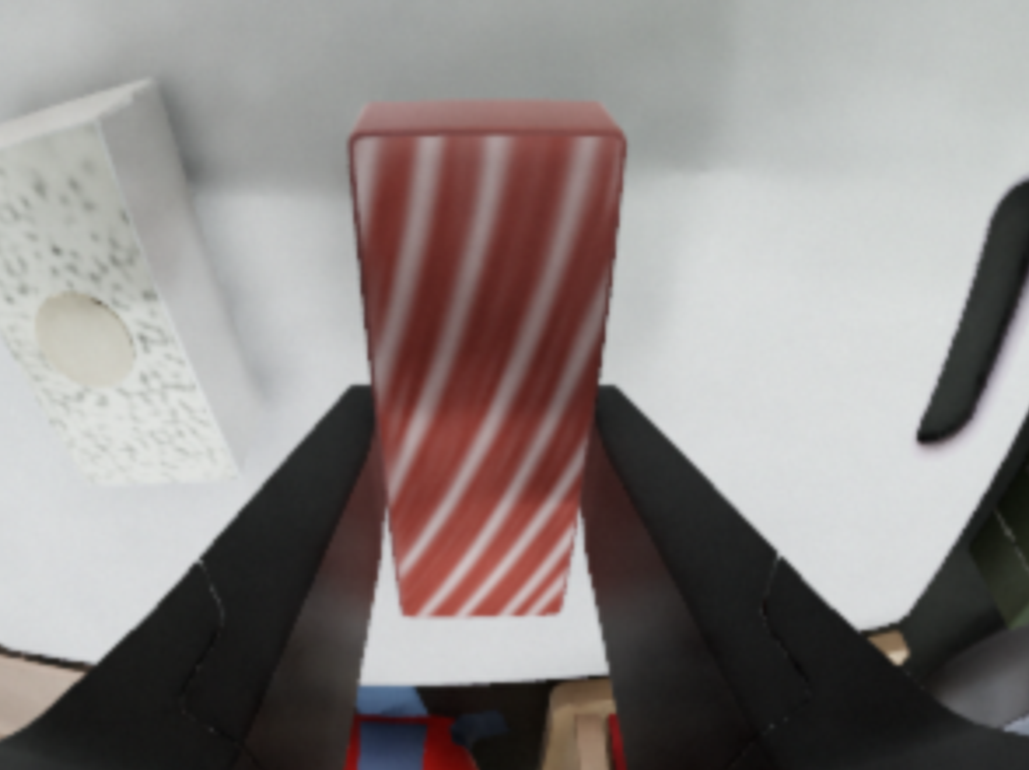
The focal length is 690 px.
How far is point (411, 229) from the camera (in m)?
0.063
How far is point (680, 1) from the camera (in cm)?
9.7
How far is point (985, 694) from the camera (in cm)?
21.0
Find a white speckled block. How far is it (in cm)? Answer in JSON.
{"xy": [155, 355], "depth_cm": 10.6}
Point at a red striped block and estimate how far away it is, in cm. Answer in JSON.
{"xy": [463, 474], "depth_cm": 8.2}
